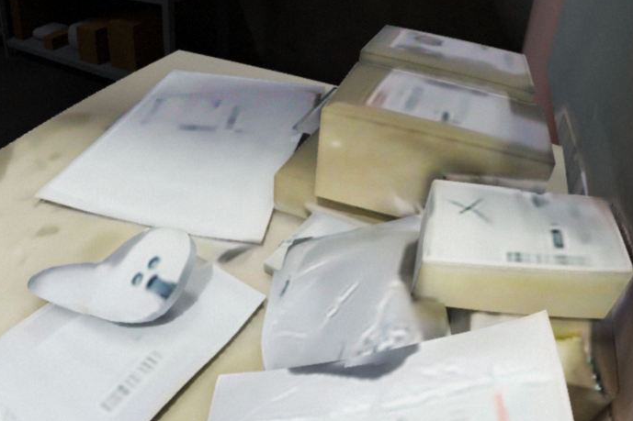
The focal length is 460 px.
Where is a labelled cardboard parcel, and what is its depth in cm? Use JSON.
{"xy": [412, 59], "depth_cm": 37.3}
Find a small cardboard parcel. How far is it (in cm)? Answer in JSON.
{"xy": [547, 249], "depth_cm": 23.8}
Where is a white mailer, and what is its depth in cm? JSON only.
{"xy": [56, 375], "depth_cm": 20.5}
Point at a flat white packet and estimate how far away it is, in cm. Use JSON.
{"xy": [312, 227], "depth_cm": 35.2}
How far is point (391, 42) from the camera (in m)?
0.409
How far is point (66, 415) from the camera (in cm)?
18.5
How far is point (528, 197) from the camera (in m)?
0.280
